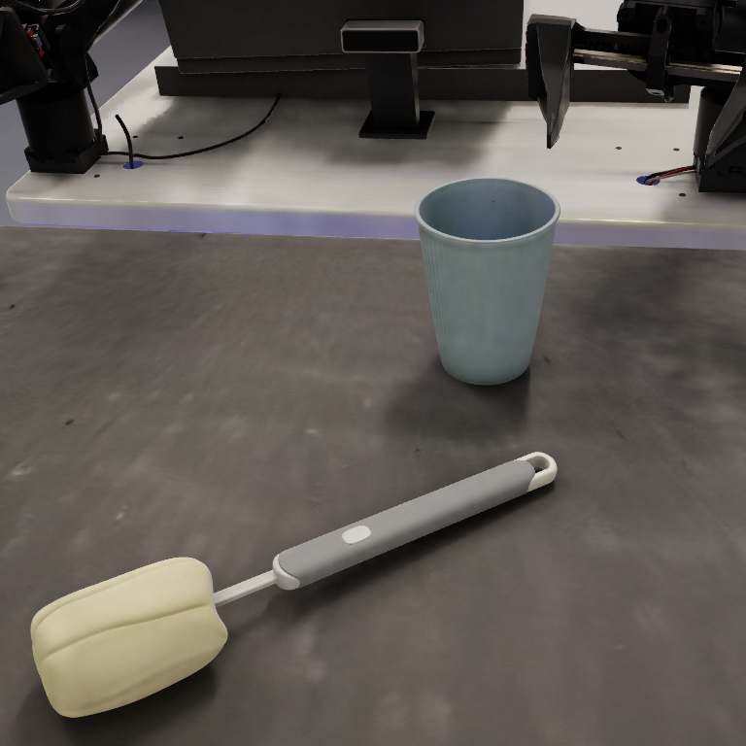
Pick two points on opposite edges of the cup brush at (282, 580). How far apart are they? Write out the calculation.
True size ~ 26.3 cm
Edges: (37, 671), (548, 483)
Size in the image = sqrt((548 - 37)**2 + (671 - 483)**2) = 544 px
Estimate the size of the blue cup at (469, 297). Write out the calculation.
True size ~ 12.4 cm
Edges: (454, 376), (494, 176)
Size in the image = sqrt((494 - 454)**2 + (376 - 176)**2) = 204 px
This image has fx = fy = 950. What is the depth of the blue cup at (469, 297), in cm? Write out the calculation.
Distance = focal length * true size / size in the image = 950 * 12.4 / 204 = 57.7 cm
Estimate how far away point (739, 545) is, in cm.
46.1
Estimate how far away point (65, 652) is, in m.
0.378
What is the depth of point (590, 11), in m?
1.081
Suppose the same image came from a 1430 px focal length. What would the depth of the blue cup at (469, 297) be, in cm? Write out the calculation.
Distance = focal length * true size / size in the image = 1430 * 12.4 / 204 = 86.9 cm
